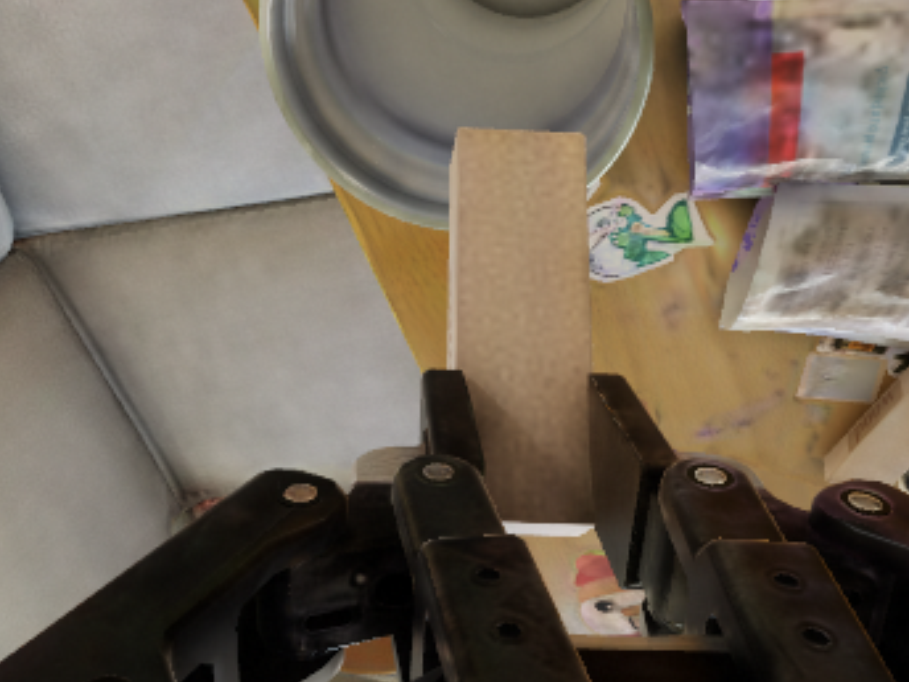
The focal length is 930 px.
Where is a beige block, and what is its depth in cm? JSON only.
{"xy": [537, 381], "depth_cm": 16.4}
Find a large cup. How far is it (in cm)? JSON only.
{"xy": [548, 30], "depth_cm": 32.5}
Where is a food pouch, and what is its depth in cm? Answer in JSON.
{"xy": [838, 62], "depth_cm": 30.0}
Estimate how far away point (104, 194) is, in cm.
117.4
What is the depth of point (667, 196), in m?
0.372
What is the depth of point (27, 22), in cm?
103.4
